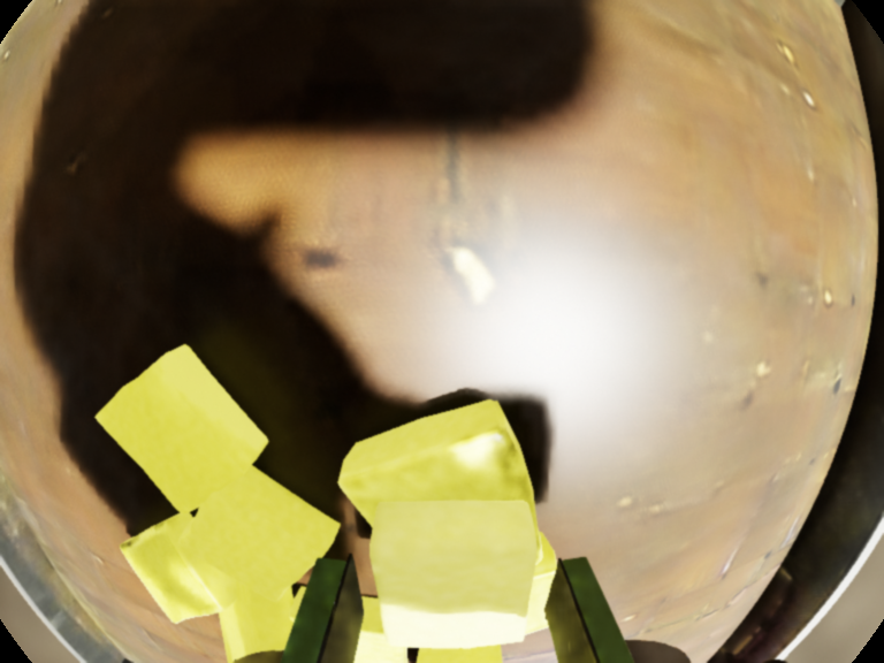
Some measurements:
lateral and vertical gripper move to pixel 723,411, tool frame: Right: 9.6 centimeters, then up: 2.8 centimeters.
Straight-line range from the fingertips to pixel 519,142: 11.1 centimeters.
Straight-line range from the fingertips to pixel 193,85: 15.9 centimeters.
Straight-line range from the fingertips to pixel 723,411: 10.4 centimeters.
